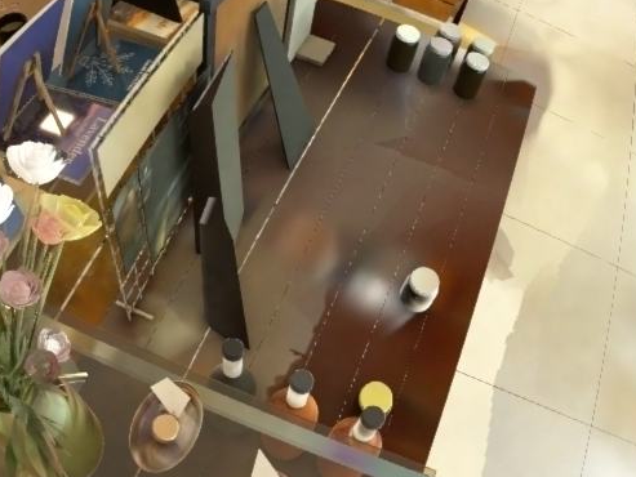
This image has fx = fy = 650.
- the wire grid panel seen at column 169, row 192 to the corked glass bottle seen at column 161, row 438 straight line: 0.51m.
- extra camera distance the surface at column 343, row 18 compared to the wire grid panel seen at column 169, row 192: 0.64m.
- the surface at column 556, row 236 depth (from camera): 2.10m.
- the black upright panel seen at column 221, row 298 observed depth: 1.06m.
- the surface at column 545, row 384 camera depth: 1.80m.
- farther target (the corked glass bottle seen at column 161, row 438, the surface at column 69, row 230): The corked glass bottle seen at column 161, row 438.
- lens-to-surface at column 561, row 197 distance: 2.20m.
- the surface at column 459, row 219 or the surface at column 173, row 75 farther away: The surface at column 459, row 219.
